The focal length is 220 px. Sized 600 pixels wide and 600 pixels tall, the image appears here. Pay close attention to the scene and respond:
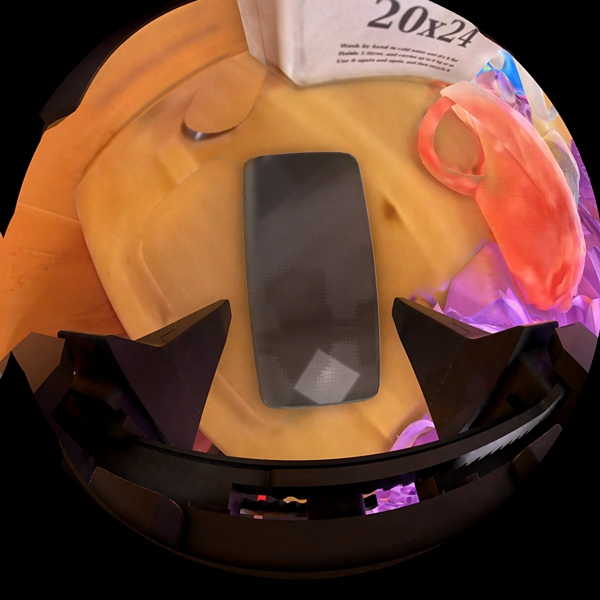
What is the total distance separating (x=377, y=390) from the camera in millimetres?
127

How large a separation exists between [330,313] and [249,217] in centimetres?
7.2

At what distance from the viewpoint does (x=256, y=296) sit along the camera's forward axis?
124mm

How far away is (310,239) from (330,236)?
12mm

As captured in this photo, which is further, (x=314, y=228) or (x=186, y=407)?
(x=314, y=228)

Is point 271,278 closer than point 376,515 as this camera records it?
No

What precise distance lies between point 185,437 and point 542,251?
213mm

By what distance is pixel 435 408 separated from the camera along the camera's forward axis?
0.072 metres

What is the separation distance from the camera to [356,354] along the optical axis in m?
0.125

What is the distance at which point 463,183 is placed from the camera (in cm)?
11.9

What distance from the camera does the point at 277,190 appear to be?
0.400ft

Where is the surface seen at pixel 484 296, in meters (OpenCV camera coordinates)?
(0.119, -0.003, 0.110)

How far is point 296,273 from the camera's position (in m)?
0.124

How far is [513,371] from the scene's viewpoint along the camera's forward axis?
41 mm

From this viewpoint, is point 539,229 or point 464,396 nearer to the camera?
point 464,396

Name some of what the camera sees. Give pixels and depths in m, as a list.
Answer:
- dark grey phone [314,332]: 0.125 m
- red plastic bag [538,237]: 0.082 m

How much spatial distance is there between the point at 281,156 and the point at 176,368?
0.425 feet

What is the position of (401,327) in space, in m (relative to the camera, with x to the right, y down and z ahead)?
(0.049, 0.013, 0.100)
